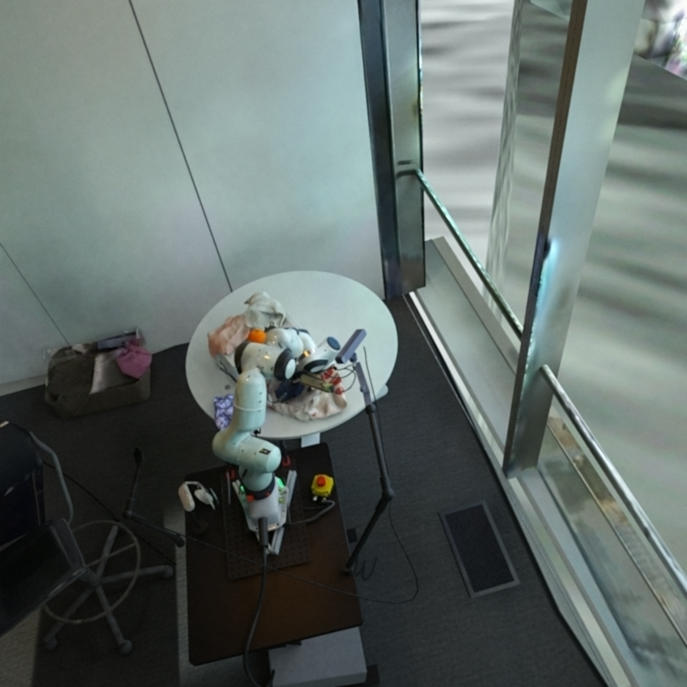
Prompt: How far off is pixel (346, 492) from the stop switch located at (322, 482)?
Response: Around 0.91 m.

Prompt: Is the pink cloth located at (234, 333) less than 1 m away from where the picture was taken? Reply YES or NO.
Response: NO.

Prompt: What is the Euclidean distance between pixel (132, 86) and pixel (481, 372)?
Response: Around 2.33 m.

Prompt: Distance of the stop switch located at (322, 482) from the lens?
Response: Around 2.53 m.

Prompt: From the camera, how far is pixel (487, 384)?
Response: Around 3.72 m.

